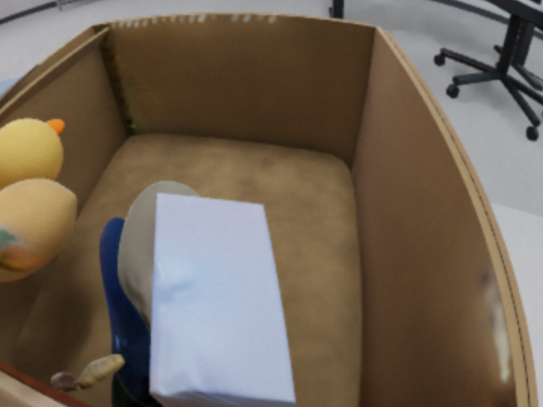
How far back from the lens is the point at (291, 241)?
[A] 9.9 centimeters
[B] 4.9 centimeters
[C] 19.9 centimeters
[D] 40.1 centimeters
Answer: [D]
Tell me the distance between the point at (171, 225) and the white box located at (202, 282).
[A] 13.3 centimeters
[B] 9.1 centimeters
[C] 4.3 centimeters
[D] 6.2 centimeters
Answer: [C]
how far is it the point at (169, 139) to the point at (291, 241)
[A] 13.1 centimeters
[B] 28.3 centimeters
[C] 19.3 centimeters
[D] 41.7 centimeters
Answer: [B]
the depth at the white box located at (202, 282)?
[A] 9.5 centimeters
[B] 16.3 centimeters
Answer: [B]
Do you think the point at (217, 342) or the point at (64, 287) is closer to the camera?
[A] the point at (64, 287)
[B] the point at (217, 342)
Answer: [B]
